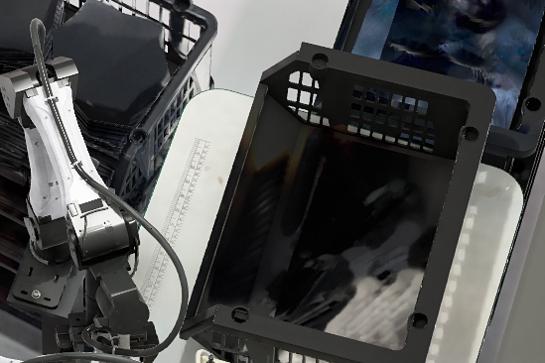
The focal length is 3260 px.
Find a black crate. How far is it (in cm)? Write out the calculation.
Position in the image: (294, 261)
Edge pixels: (223, 193), (454, 256)
Size in pixels = sqrt((454 - 223)^2 + (256 - 193)^2) = 239 px
True size: about 35.8 cm
Distance = focal length * true size / size in pixels = 3260 * 35.8 / 239 = 488.3 cm
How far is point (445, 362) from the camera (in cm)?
467.6
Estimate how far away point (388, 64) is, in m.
4.694
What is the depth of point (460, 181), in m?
4.600
